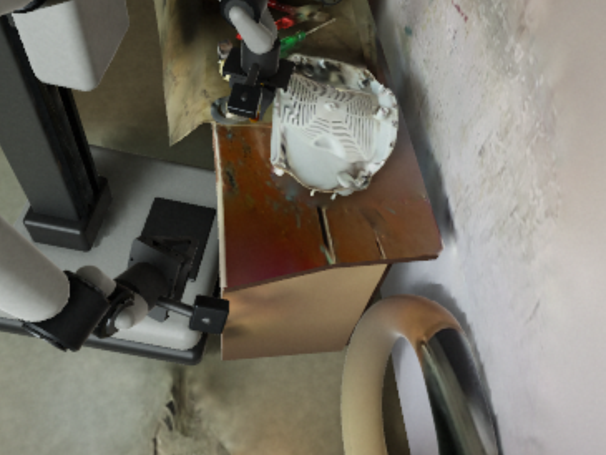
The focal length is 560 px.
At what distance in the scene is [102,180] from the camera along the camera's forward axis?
1275mm

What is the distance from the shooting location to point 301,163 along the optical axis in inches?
39.06

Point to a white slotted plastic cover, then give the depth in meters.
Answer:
(317, 115), 1.021 meters

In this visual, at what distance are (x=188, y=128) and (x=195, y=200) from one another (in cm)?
31.1

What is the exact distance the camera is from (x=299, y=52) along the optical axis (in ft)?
3.872

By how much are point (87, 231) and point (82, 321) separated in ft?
2.451

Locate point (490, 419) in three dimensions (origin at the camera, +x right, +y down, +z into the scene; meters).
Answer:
(0.300, 0.306, 0.879)

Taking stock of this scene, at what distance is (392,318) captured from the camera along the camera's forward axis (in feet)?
3.441

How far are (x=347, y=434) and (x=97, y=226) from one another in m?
0.729

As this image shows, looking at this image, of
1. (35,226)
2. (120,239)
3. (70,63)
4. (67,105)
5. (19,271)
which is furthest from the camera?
(120,239)

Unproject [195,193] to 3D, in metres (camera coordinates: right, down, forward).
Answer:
(-0.263, -0.084, 1.387)

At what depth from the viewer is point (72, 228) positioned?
1202 millimetres

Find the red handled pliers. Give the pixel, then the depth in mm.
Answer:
(288, 20), 1209 mm

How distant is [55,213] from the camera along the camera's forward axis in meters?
1.201

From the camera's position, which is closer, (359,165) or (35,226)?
(359,165)

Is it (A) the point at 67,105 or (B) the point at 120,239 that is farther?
(B) the point at 120,239

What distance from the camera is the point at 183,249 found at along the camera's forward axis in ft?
4.241

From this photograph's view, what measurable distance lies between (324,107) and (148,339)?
24.34 inches

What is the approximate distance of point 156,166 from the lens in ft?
4.643
